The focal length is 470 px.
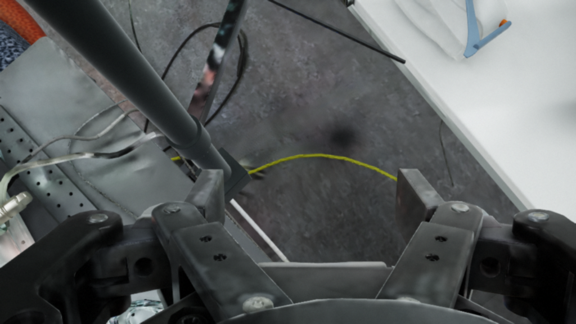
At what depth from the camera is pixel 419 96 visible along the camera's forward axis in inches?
60.36

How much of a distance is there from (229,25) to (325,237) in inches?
38.54

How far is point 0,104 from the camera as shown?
0.785 meters

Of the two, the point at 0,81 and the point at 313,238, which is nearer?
the point at 0,81

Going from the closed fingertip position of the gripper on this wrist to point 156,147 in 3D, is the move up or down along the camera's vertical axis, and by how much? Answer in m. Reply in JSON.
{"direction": "up", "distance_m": 0.033}

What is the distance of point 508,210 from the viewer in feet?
4.690

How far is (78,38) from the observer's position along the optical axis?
11.20 inches

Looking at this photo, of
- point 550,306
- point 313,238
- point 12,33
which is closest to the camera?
point 550,306

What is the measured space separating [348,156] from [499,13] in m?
0.884

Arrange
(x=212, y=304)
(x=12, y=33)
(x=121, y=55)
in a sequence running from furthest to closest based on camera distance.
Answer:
(x=12, y=33) → (x=121, y=55) → (x=212, y=304)

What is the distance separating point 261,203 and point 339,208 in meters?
0.243

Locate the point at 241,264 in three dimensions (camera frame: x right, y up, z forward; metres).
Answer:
(-0.009, -0.020, 0.092)

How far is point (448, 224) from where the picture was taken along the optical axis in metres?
0.119

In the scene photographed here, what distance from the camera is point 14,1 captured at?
1.174 metres

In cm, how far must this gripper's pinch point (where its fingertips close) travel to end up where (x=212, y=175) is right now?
3.8

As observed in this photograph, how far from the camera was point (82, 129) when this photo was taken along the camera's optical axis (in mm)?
766

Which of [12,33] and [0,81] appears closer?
[0,81]

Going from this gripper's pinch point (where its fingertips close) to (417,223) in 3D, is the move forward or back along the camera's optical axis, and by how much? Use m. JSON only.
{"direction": "back", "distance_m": 0.035}

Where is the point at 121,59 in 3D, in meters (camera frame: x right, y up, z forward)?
(-0.115, 0.070, 0.324)

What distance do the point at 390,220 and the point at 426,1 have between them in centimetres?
85.3

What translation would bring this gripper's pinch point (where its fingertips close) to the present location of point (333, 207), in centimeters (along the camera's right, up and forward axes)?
(13.5, -13.0, 127.9)

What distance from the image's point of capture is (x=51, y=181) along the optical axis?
0.734 metres

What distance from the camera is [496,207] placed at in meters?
1.433

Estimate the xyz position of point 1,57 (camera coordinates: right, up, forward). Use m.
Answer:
(-0.604, 0.221, 0.994)

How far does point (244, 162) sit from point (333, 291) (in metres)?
1.423

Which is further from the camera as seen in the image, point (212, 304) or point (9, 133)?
point (9, 133)

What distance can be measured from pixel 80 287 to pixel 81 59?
169.4 centimetres
